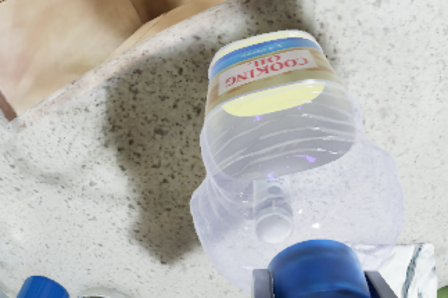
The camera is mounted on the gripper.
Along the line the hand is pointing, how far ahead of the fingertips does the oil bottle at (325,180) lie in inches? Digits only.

0.3

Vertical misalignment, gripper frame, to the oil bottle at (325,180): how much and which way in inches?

up by 1.8

